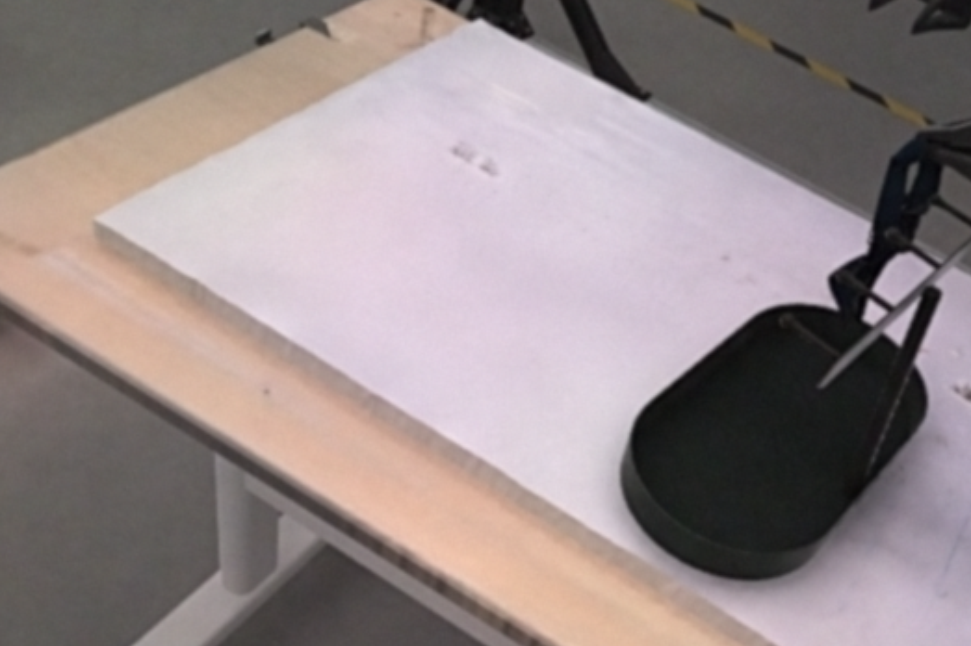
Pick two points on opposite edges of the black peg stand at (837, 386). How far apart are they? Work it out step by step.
Physical size ≈ 15.8 cm
Edges: (772, 306), (897, 458)
Apparent size = √((897 − 772)² + (458 − 306)²) = 197 px
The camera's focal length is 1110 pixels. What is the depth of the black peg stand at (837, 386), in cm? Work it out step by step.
Depth = focal length × physical size ÷ apparent size = 1110 × 15.8 ÷ 197 = 89.0 cm
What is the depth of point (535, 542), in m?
0.743
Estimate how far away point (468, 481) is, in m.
0.765
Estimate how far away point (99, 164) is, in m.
0.894
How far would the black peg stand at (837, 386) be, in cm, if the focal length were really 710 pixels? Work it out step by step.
Depth = focal length × physical size ÷ apparent size = 710 × 15.8 ÷ 197 = 56.9 cm
